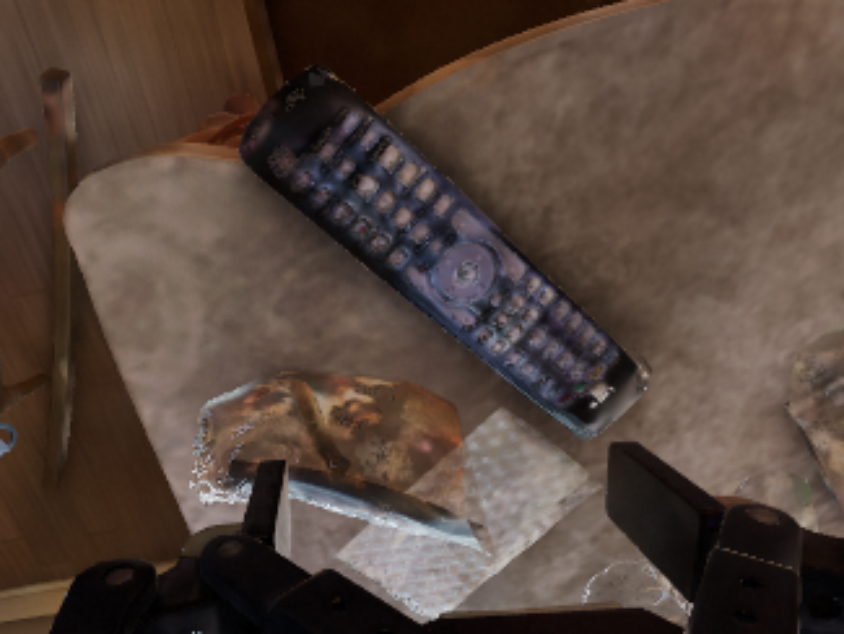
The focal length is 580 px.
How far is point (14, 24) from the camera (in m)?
0.701
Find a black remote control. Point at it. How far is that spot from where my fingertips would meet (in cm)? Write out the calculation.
Where the fingertips would meet: at (439, 465), depth ≈ 16.8 cm
Black remote control: at (577, 359), depth ≈ 25.6 cm
Forward = object depth − fingertip depth = 25.6 − 16.8 = 8.8 cm
Right of the fingertips ≈ 7.7 cm
Down from the fingertips ≈ -2.7 cm
Total distance = √(forward² + right² + down²) = √(8.8² + 7.7² + (-2.7)²) = 12.0 cm
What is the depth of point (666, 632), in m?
0.085
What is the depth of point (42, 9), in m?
0.695
